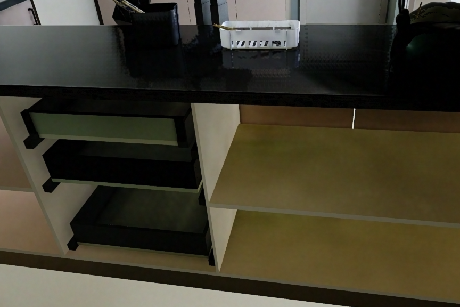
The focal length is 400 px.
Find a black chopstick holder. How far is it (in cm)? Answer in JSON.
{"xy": [163, 30], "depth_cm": 132.3}
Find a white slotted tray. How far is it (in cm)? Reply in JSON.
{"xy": [292, 33], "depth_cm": 124.0}
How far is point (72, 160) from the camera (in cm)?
134.5
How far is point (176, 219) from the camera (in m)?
1.65
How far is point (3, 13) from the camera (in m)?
2.12
